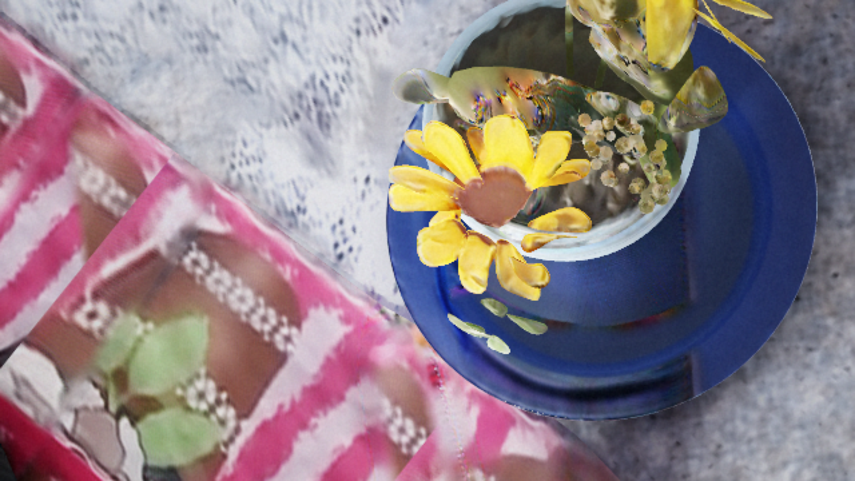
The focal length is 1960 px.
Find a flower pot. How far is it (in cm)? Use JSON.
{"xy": [572, 80], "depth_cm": 82.3}
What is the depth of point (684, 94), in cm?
77.0
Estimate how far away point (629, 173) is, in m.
0.854
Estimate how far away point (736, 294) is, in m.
0.901
